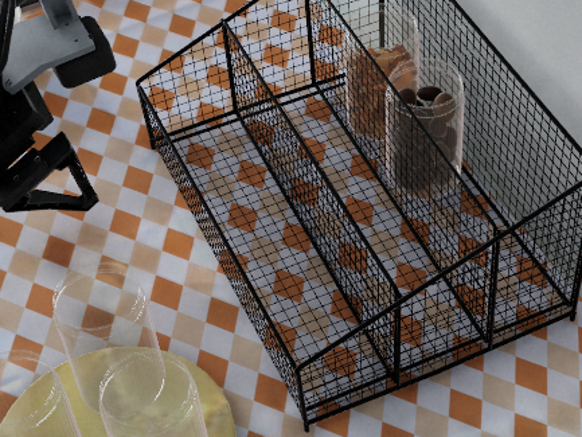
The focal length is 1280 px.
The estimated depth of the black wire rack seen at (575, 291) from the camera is 1.22 meters.
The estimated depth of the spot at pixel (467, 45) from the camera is 1.27 meters.
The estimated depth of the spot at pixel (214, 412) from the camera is 1.19 meters.
